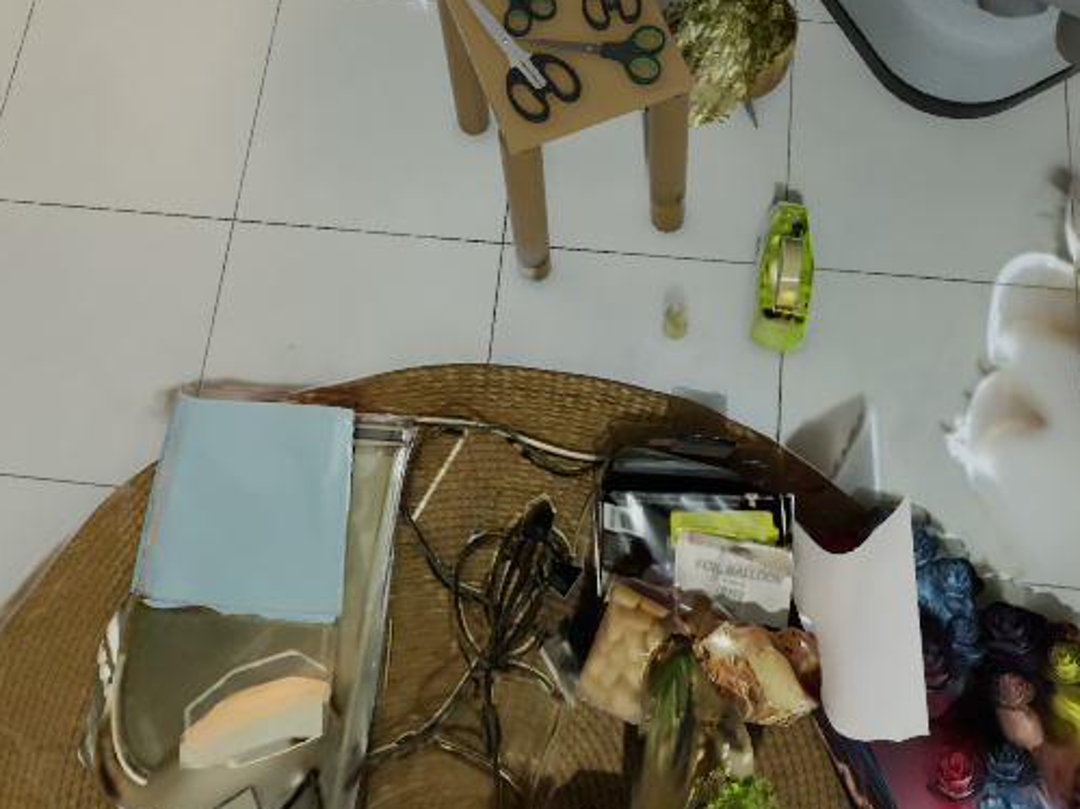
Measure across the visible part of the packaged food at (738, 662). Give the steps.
Real span: about 15.5 cm
Edge pixels: (692, 647), (820, 690)
Span in the image = sqrt((820 - 692)^2 + (690 - 647)^2) = 135 px
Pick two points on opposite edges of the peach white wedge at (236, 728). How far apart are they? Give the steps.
Real span: about 19.1 cm
Edge pixels: (179, 745), (328, 703)
Span in the image = sqrt((328 - 179)^2 + (745 - 703)^2) = 155 px
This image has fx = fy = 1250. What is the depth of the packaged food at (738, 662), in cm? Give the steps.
Distance = focal length * real span / span in the image = 1250 * 15.5 / 135 = 143.5 cm
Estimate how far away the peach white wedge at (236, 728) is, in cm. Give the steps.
Distance = focal length * real span / span in the image = 1250 * 19.1 / 155 = 154.0 cm
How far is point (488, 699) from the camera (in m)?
1.679
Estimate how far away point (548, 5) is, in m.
1.570
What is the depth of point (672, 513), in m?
1.612
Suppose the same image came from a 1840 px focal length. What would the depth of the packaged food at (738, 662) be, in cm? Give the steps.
Distance = focal length * real span / span in the image = 1840 * 15.5 / 135 = 211.3 cm
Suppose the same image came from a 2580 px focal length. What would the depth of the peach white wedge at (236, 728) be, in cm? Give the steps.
Distance = focal length * real span / span in the image = 2580 * 19.1 / 155 = 317.9 cm
